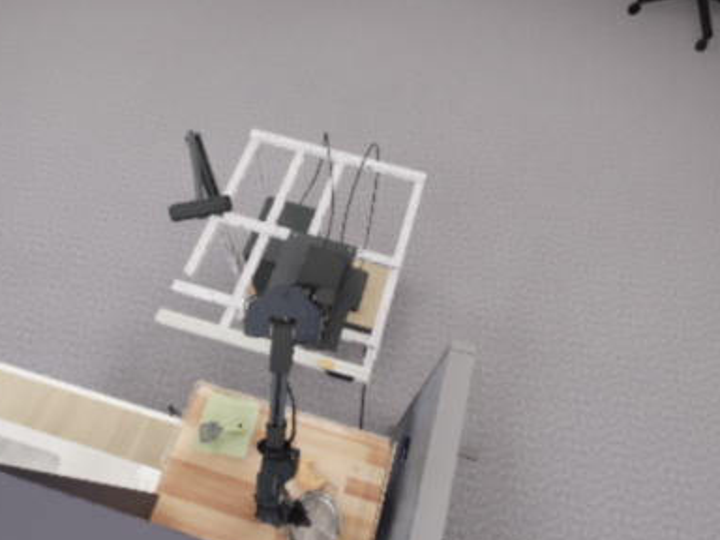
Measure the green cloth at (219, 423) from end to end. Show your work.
Real size: about 10.2 cm
Edge pixels: (201, 418), (252, 433)
Size in the image = sqrt((252 - 201)^2 + (433 - 418)^2) = 53 px
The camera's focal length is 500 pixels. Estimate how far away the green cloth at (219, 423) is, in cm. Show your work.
Depth = focal length * real size / size in the image = 500 * 10.2 / 53 = 96.2 cm
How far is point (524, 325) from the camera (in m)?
1.727
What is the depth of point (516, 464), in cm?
151.7
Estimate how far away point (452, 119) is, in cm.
214.7
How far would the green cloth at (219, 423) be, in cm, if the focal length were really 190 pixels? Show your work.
Depth = focal length * real size / size in the image = 190 * 10.2 / 53 = 36.6 cm
